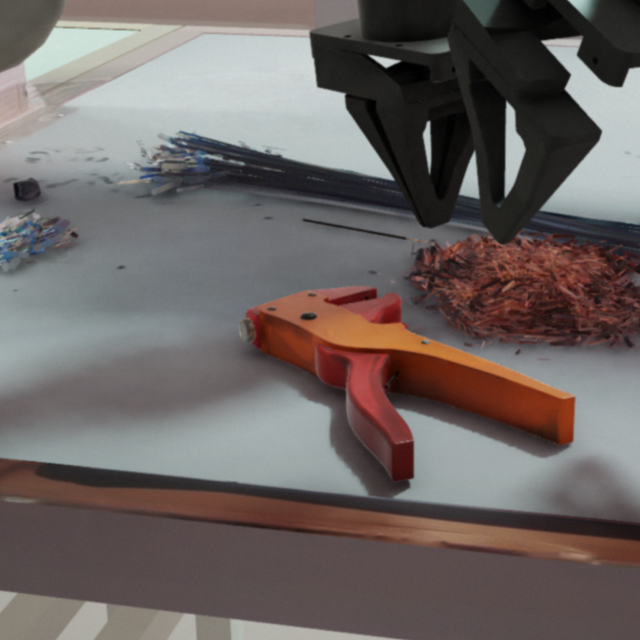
Along the viewing direction, how far away is the spot at pixel (345, 385)?
[A] 0.89 m [B] 1.25 m [C] 0.63 m [D] 0.45 m
=> [C] 0.63 m
What depth would a depth sensor at the camera report for the spot at pixel (419, 266)?
[A] 2.10 m [B] 0.79 m [C] 1.29 m [D] 0.48 m
=> [B] 0.79 m
How far is the spot at pixel (483, 166) from me, looking through this camera?
[A] 0.30 m [B] 0.18 m [C] 0.10 m [D] 0.53 m
=> [D] 0.53 m
which is deeper the spot at pixel (455, 132) or the spot at pixel (458, 2)
[A] the spot at pixel (458, 2) [B] the spot at pixel (455, 132)
=> [B] the spot at pixel (455, 132)
In three-dimensional space, how far apart are the spot at pixel (603, 54) and the spot at pixel (455, 132)?
[A] 0.29 m [B] 0.54 m [C] 1.01 m
=> [A] 0.29 m
Which of the spot at pixel (603, 54) and the spot at pixel (131, 167) is the camera farther from?
[A] the spot at pixel (131, 167) [B] the spot at pixel (603, 54)
=> [A] the spot at pixel (131, 167)
